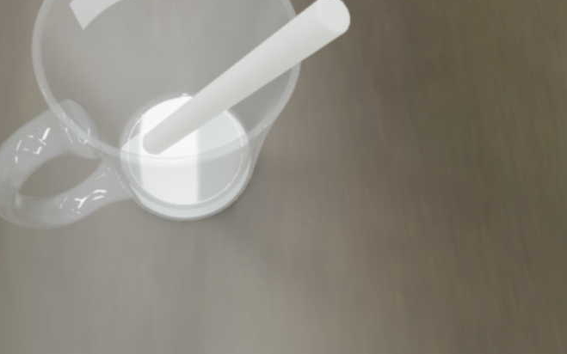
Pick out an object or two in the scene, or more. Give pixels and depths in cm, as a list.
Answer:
- white straw (290, 37): 17.3 cm

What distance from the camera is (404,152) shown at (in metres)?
0.30

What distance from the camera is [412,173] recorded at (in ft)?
0.97

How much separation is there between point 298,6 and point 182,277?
6.06 inches

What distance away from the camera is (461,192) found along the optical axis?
294 mm

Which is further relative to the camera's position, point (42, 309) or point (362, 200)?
point (362, 200)

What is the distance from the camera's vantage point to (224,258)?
0.27 m

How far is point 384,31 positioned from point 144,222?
15.9 centimetres

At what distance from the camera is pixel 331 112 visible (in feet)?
0.99

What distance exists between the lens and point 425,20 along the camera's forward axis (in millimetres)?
326

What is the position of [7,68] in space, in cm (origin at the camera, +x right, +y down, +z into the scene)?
(-13.3, -5.3, 29.2)

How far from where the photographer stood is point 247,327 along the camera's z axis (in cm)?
26.3

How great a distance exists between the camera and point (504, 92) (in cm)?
31.6

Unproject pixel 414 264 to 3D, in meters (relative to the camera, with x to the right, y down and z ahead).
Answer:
(0.061, 0.040, 0.280)

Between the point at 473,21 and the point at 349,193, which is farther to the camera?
the point at 473,21

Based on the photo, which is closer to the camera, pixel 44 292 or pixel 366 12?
pixel 44 292
